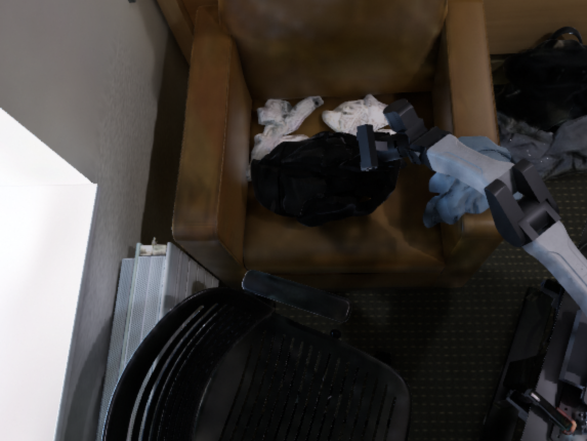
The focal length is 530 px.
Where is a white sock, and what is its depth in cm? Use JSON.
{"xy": [360, 114], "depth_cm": 155.7}
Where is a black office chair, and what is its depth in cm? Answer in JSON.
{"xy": [204, 362], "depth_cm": 112.8}
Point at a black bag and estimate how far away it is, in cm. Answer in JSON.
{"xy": [564, 93], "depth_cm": 185.2}
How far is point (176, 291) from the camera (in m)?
1.36
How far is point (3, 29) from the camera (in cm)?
91.6
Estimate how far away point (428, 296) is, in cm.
183.0
